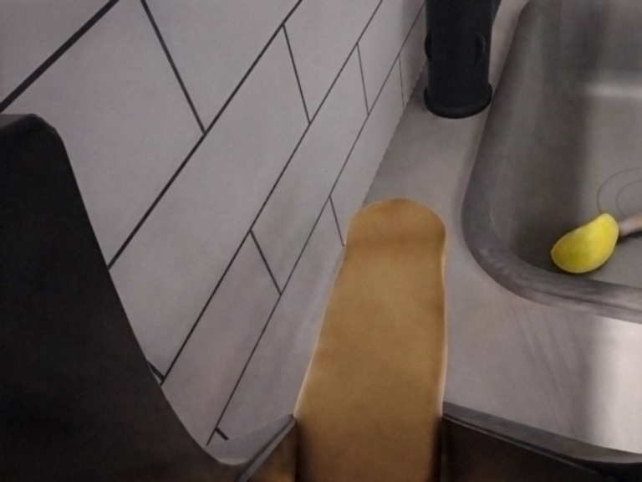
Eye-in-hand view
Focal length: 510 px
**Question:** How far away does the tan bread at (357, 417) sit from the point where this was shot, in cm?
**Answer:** About 11.2 centimeters.

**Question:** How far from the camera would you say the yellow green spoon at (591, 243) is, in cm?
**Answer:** The depth is 25.7 centimeters.

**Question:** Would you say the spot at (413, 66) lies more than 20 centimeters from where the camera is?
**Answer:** yes

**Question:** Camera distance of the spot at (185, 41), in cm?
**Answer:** Roughly 11.5 centimeters.

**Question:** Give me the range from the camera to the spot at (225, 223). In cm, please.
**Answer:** Its depth is about 14.3 centimeters.

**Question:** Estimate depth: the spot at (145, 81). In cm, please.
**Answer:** Its depth is about 10.6 centimeters.

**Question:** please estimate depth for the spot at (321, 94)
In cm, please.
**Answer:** I'd say 18.5 centimeters.

